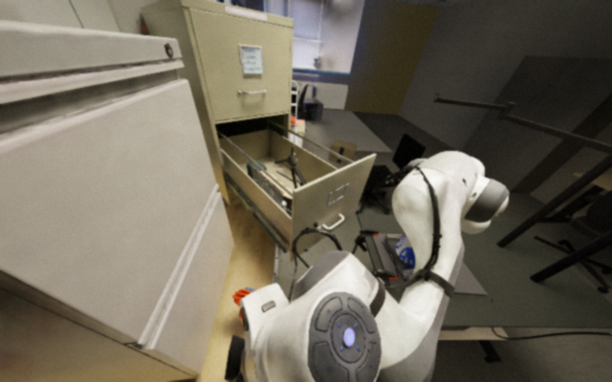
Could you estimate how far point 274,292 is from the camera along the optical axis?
0.941 feet

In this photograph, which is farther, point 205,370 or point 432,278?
point 205,370

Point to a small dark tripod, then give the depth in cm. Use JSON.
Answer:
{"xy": [292, 159], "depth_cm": 67.0}

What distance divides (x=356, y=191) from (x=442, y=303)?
440 millimetres

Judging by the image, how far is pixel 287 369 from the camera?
0.493 ft

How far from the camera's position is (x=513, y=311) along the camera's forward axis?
0.77 m

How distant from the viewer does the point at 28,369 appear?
10.73 inches

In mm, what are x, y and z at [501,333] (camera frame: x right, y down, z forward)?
(1392, 1018, 1273)

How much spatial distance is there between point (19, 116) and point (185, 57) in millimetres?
634

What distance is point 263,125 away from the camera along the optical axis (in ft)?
3.70

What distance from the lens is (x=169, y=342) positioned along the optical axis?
312 millimetres

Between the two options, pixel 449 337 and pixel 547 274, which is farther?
pixel 449 337

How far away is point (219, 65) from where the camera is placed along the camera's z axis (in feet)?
1.97

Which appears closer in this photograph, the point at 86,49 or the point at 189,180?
the point at 86,49

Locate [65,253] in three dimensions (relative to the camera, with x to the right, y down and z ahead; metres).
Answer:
(-0.221, 0.058, 0.165)

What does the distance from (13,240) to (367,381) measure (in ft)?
0.94

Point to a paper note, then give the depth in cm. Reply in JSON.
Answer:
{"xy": [255, 58], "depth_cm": 65.7}

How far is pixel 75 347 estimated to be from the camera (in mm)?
234

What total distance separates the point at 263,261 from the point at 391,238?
69.5 cm
